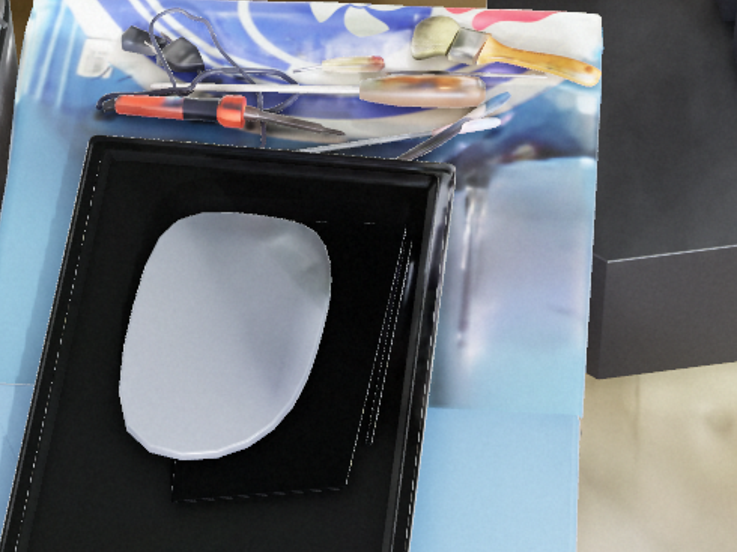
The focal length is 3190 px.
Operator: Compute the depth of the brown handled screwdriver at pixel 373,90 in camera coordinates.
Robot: 2.95 m
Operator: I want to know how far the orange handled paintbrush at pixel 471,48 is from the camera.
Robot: 2.99 m
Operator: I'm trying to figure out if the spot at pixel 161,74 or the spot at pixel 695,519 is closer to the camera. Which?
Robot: the spot at pixel 161,74
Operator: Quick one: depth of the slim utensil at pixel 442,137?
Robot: 2.92 m
